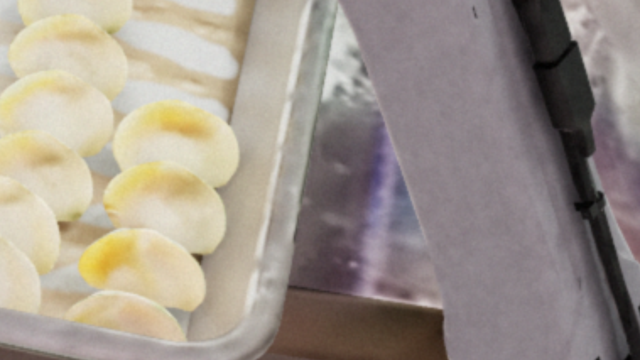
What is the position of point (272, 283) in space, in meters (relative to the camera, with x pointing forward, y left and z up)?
(1.407, 0.018, -0.040)

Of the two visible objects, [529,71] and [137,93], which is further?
[137,93]

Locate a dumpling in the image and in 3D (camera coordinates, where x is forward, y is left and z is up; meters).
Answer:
(100, 267), at (1.435, 0.087, -0.035)

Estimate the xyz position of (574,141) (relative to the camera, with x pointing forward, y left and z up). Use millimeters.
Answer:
(1186, -83, 13)

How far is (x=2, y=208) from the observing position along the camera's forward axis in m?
1.441

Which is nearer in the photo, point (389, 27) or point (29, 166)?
point (389, 27)

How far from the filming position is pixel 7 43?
153.8cm

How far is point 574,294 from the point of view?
120.6 cm

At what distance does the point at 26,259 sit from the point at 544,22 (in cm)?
32.3

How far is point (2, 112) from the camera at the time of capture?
1480mm

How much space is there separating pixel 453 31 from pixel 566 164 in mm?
71

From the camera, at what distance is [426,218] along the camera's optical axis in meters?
1.210

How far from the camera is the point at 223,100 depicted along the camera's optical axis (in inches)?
60.48

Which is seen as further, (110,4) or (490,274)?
(110,4)

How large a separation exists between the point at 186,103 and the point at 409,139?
30.6 cm

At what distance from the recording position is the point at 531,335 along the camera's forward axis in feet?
3.963

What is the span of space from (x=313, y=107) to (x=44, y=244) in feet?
0.417

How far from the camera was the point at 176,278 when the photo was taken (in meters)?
1.438
